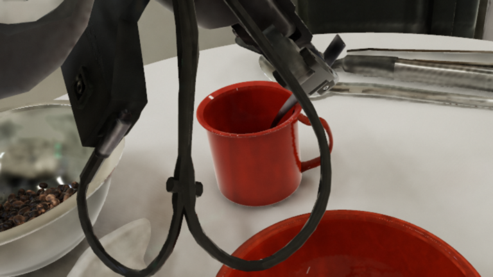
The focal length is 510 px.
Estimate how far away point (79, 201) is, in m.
0.268
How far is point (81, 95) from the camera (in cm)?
26.0
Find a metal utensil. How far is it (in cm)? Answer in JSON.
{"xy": [336, 47], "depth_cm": 39.7}
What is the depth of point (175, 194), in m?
0.217
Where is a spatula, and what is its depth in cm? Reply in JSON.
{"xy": [438, 72], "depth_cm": 57.5}
